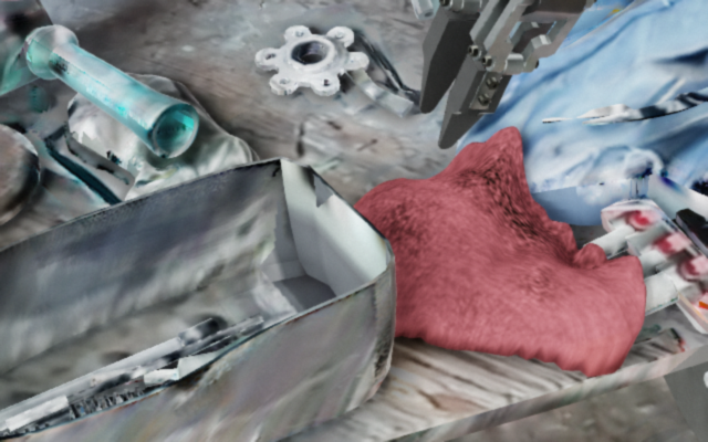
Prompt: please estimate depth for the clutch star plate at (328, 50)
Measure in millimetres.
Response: The camera is 1023mm from the clutch star plate at (328, 50).

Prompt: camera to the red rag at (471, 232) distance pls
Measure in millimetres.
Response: About 868mm.

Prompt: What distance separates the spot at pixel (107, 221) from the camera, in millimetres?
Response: The depth is 832mm.

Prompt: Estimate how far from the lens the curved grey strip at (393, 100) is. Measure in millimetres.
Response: It's 991mm away.

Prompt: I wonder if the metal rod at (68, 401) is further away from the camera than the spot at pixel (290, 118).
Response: Nope.

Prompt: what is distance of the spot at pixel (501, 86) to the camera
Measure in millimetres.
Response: About 740mm from the camera.

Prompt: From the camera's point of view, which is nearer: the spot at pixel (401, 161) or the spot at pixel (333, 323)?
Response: It's the spot at pixel (333, 323).

